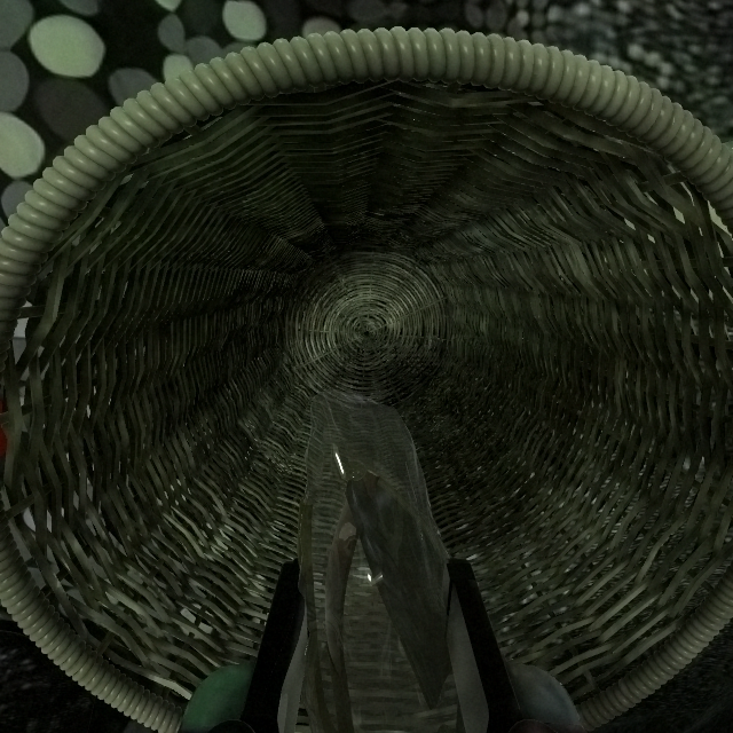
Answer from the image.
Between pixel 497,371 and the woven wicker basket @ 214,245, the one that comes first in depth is the woven wicker basket @ 214,245.
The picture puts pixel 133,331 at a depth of 14.7 centimeters.
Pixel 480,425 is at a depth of 31.0 centimeters.
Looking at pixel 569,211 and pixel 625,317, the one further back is pixel 625,317.
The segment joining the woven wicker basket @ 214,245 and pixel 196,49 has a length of 24.5 centimeters.
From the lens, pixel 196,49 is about 28.8 centimeters away.
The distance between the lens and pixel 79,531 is 14.6 centimeters.
